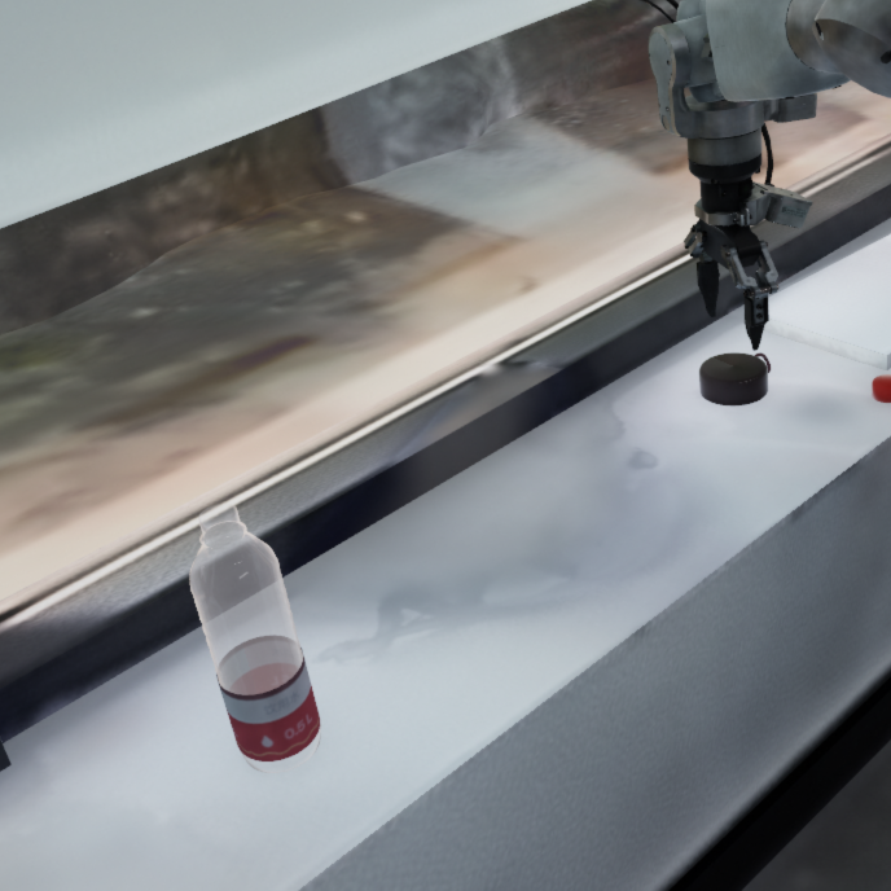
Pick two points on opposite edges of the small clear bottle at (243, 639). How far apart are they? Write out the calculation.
Real span ≈ 6.0 cm
Edges: (210, 649), (293, 625)
Span in pixels = sqrt((293 - 210)^2 + (649 - 625)^2) = 86 px
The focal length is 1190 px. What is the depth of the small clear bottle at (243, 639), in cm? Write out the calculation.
Distance = focal length * real span / span in pixels = 1190 * 6.0 / 86 = 83.0 cm
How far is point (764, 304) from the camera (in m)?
1.156
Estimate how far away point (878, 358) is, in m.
1.246
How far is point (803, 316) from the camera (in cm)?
134.3
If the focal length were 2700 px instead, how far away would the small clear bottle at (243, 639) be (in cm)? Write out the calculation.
Distance = focal length * real span / span in pixels = 2700 * 6.0 / 86 = 188.4 cm
